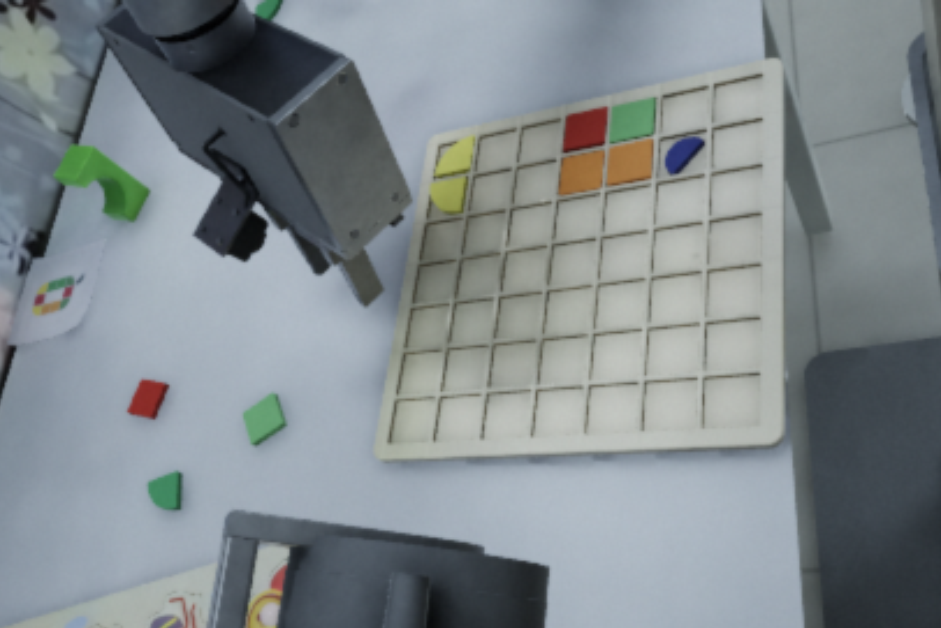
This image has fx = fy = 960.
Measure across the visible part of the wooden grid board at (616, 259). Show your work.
True size ≈ 22.1 cm
Opposite edges: (405, 267), (785, 253)
Size in the image = √((785 − 405)² + (267 − 253)²) = 380 px
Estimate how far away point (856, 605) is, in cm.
105.0
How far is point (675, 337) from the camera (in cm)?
48.1
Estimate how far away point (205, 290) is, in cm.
68.1
